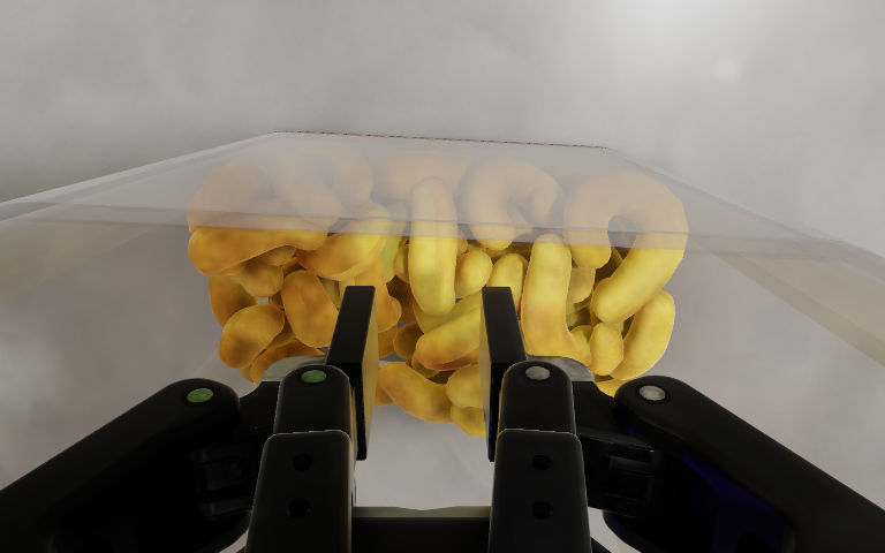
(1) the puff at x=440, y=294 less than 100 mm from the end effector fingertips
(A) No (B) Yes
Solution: (B) Yes
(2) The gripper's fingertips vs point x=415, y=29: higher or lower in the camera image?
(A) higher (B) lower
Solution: (B) lower
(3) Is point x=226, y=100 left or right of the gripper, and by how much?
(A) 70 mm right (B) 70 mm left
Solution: (B) 70 mm left
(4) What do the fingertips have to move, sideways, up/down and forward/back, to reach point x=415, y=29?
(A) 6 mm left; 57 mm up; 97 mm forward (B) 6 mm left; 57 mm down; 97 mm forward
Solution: (A) 6 mm left; 57 mm up; 97 mm forward
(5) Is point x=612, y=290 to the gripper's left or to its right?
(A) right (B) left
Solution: (A) right
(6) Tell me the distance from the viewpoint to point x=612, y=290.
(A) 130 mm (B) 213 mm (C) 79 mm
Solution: (B) 213 mm
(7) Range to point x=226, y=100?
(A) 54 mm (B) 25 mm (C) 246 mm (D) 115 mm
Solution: (C) 246 mm
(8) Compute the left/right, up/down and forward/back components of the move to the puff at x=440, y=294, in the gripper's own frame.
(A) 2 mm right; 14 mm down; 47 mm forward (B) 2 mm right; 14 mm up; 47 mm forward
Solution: (A) 2 mm right; 14 mm down; 47 mm forward
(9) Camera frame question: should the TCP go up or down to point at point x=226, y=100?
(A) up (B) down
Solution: (A) up
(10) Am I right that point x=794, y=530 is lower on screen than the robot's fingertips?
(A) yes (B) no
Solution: (A) yes
